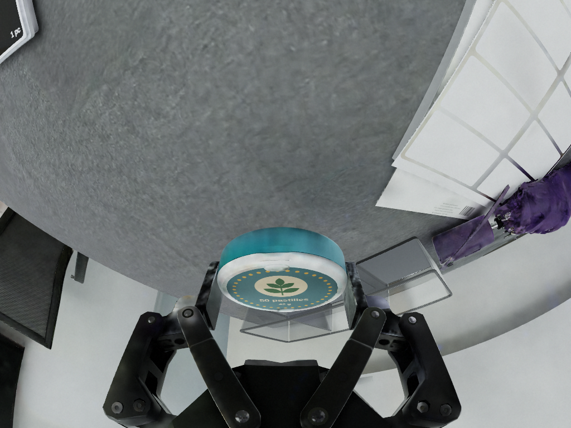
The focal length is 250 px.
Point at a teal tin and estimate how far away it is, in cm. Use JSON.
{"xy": [270, 240], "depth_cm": 12.2}
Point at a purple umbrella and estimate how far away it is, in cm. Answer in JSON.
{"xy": [541, 203], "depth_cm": 17.1}
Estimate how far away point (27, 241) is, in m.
0.620
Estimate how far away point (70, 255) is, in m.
0.729
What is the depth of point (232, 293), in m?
0.147
